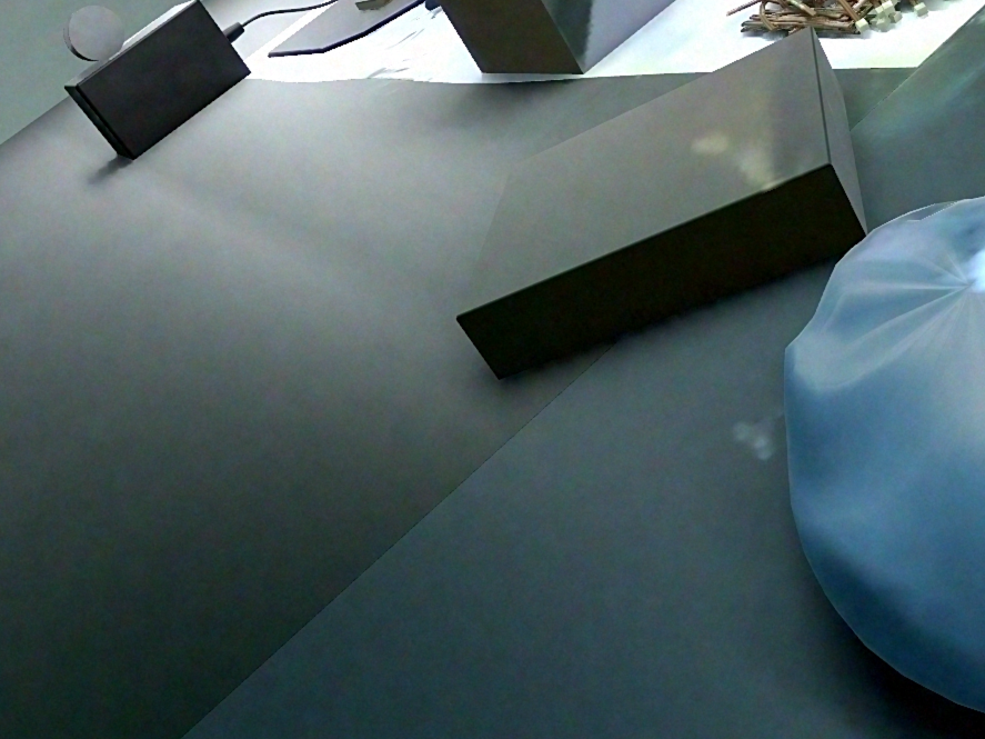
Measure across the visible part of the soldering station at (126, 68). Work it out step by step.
Actual span: about 18.2 cm
Opposite edges: (78, 105), (206, 10)
Apparent span = sqrt((206 - 78)^2 + (105 - 10)^2) = 159 px
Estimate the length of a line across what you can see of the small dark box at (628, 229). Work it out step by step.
Actual span: about 13.8 cm
Opposite edges: (459, 308), (849, 128)
Apparent span = sqrt((849 - 459)^2 + (308 - 128)^2) = 430 px
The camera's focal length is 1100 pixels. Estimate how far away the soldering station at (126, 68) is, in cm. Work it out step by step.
Distance from the camera = focal length * actual span / apparent span = 1100 * 18.2 / 159 = 125.9 cm
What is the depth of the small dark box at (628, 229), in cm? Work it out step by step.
Distance from the camera = focal length * actual span / apparent span = 1100 * 13.8 / 430 = 35.3 cm
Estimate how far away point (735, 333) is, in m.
0.324
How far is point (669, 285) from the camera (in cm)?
34.3
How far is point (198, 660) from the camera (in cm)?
34.2
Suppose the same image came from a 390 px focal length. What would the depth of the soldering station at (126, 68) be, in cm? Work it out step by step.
Distance from the camera = focal length * actual span / apparent span = 390 * 18.2 / 159 = 44.6 cm
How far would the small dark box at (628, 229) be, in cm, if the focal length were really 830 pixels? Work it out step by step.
Distance from the camera = focal length * actual span / apparent span = 830 * 13.8 / 430 = 26.6 cm
